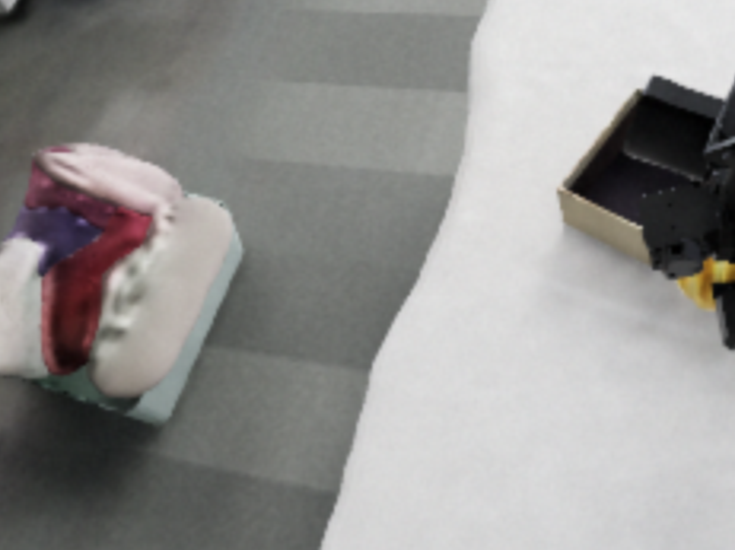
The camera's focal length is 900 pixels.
Quick one: depth of the beige cloth at (x=138, y=329)?
1.72 m

Width across the beige cloth at (x=138, y=329), please.
0.22 m

real length of the beige cloth at (x=138, y=329)?
0.44 m

how far apart the beige cloth at (x=138, y=329) and the dark red cloth at (x=62, y=309)
0.18 m

